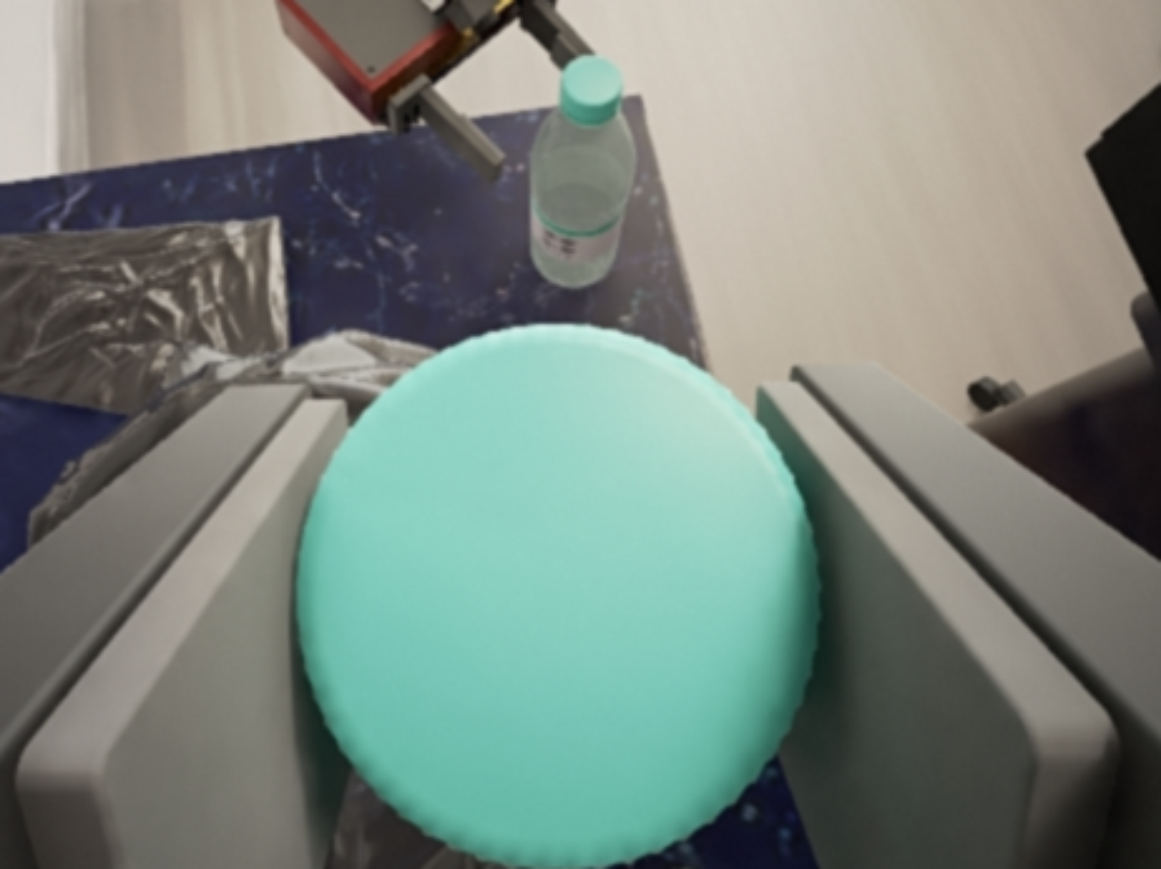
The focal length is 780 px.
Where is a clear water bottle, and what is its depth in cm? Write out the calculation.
Position in the image: (589, 207)
Edge pixels: (530, 197), (628, 197)
Size in the image = 628 - 530 = 98 px
Real size ≈ 6.1 cm
Depth = focal length × real size / size in the image = 780 × 6.1 / 98 = 48.6 cm
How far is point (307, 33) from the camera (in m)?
0.447
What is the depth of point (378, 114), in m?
0.468
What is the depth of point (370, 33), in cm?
44.6
